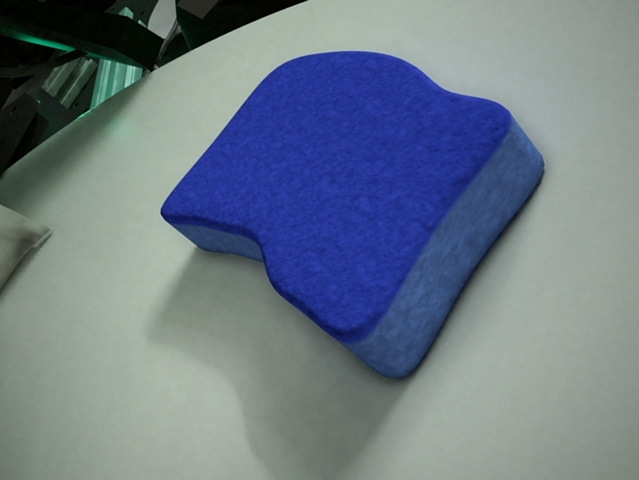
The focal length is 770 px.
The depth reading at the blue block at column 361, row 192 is 17.5cm.
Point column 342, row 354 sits 17.6cm from the camera.
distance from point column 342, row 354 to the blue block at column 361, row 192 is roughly 3.7cm
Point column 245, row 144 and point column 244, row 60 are 10.4cm apart.
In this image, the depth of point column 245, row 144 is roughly 22.8cm.
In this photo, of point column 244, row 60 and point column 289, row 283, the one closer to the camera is point column 289, row 283.
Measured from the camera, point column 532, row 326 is 14.7cm away.
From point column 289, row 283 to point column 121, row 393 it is 8.4cm.
